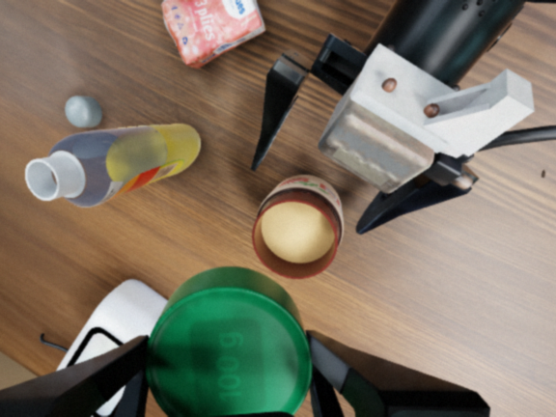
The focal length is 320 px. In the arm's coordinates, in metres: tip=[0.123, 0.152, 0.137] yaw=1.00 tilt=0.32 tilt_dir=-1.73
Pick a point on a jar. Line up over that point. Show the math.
Jar: pixel (307, 228)
Where the gripper would land: (276, 244)
Offset right in the image ≈ 0.022 m
Offset up in the image ≈ 0.017 m
Image right, in the arm's axes = (cos(yaw), sin(yaw)) = (cos(1.00), sin(1.00)) = (0.540, 0.841)
Image up, in the arm's axes = (-sin(yaw), cos(yaw)) = (-0.841, 0.540)
Move = offset right × image right + offset up × image up = 0.022 × (0.540, 0.841) + 0.017 × (-0.841, 0.540) = (-0.002, 0.028) m
New position = tip + move = (0.123, 0.152) + (-0.002, 0.028) = (0.121, 0.180) m
Distance to move = √((-0.002)² + 0.028²) = 0.028 m
Lined up to begin with (within 0.02 m)? 0.028 ≥ 0.02, so no
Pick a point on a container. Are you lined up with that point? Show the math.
Container: pixel (131, 164)
Where the gripper would land: (276, 244)
Offset right in the image ≈ -0.086 m
Offset up in the image ≈ 0.067 m
Image right, in the arm's axes = (cos(yaw), sin(yaw)) = (cos(1.00), sin(1.00)) = (0.540, 0.841)
Image up, in the arm's axes = (-sin(yaw), cos(yaw)) = (-0.841, 0.540)
Move = offset right × image right + offset up × image up = -0.086 × (0.540, 0.841) + 0.067 × (-0.841, 0.540) = (-0.103, -0.036) m
New position = tip + move = (0.123, 0.152) + (-0.103, -0.036) = (0.020, 0.116) m
Distance to move = √((-0.103)² + (-0.036)²) = 0.109 m
Lined up (within 0.02 m)? 0.109 ≥ 0.02, so no
